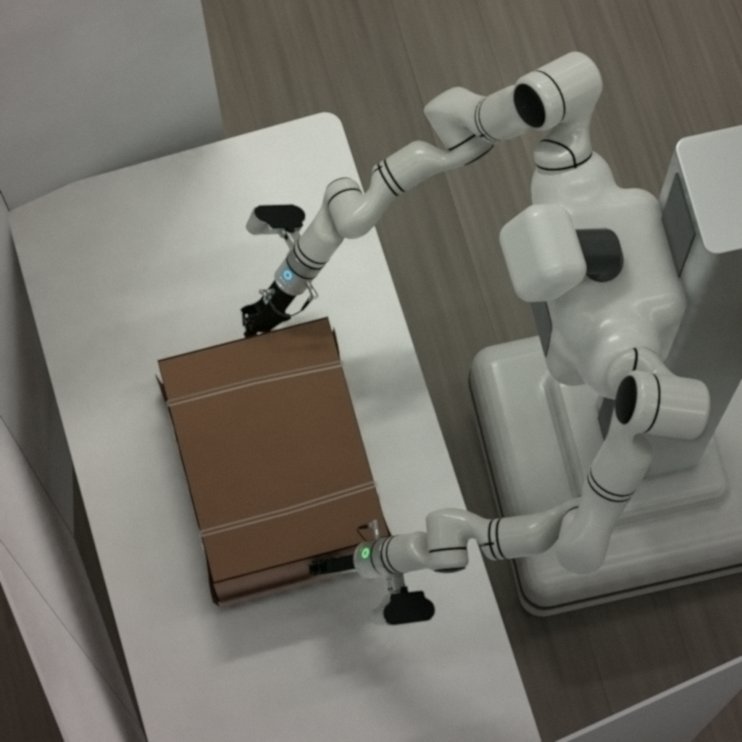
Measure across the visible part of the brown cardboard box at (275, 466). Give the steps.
Real size ≈ 40.9 cm
Endpoints: (242, 337), (306, 584)
Size in pixels = sqrt((306 - 242)^2 + (584 - 337)^2) = 255 px
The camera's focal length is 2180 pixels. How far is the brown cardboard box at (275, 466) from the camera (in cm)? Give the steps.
Distance = focal length * real size / size in pixels = 2180 * 40.9 / 255 = 349.7 cm
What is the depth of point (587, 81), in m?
3.015
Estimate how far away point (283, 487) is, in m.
3.408
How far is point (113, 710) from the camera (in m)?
3.515
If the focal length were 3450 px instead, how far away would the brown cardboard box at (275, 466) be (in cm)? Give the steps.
Distance = focal length * real size / size in pixels = 3450 * 40.9 / 255 = 553.4 cm
